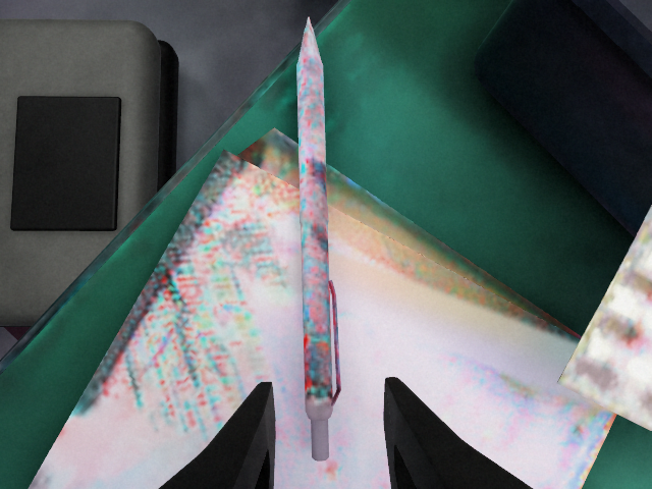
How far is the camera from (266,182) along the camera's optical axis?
6.07 inches

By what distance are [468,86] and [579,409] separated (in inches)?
4.36

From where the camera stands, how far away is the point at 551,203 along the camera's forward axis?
16.3cm

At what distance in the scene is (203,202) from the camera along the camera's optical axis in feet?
0.50

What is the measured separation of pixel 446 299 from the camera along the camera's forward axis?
0.15 meters

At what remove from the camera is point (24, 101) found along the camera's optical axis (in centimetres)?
70.9

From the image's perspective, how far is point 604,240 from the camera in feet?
0.53

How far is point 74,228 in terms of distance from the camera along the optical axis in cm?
69.4

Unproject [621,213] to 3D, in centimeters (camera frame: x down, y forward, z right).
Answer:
(-1.0, 15.6, 9.5)

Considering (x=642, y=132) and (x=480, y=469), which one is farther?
(x=642, y=132)

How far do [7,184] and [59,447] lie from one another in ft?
2.27

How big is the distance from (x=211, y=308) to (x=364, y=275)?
4.9cm

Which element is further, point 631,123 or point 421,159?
point 421,159

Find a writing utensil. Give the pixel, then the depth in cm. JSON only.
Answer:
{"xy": [313, 366], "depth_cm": 14.1}

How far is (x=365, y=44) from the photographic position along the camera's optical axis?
6.56 inches

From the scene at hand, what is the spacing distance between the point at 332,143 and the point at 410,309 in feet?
0.20

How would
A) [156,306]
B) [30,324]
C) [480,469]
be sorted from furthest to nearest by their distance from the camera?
[30,324], [156,306], [480,469]

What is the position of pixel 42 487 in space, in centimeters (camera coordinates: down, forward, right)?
(7.2, 14.5, -8.5)
